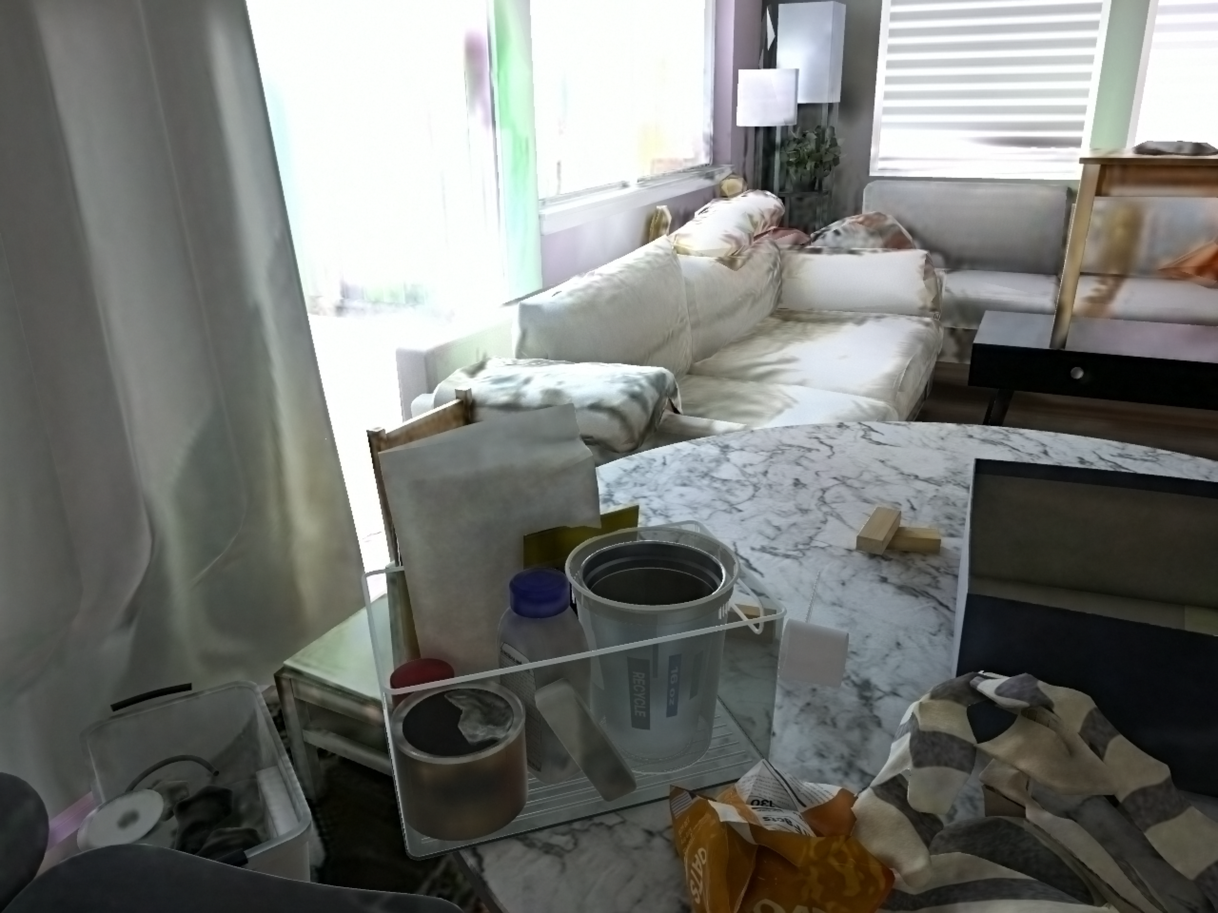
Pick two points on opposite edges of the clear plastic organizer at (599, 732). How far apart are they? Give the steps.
Real size ≈ 24.7 cm
Edges: (384, 717), (780, 655)
Apparent size = sqrt((780 - 384)^2 + (717 - 655)^2) = 401 px
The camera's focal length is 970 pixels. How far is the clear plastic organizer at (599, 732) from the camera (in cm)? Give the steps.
Depth = focal length * real size / apparent size = 970 * 24.7 / 401 = 59.7 cm
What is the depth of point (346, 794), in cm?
172.8
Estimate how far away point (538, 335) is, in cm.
219.3
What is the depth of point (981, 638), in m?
0.645
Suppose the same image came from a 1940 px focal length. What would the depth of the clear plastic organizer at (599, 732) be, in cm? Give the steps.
Depth = focal length * real size / apparent size = 1940 * 24.7 / 401 = 119.5 cm
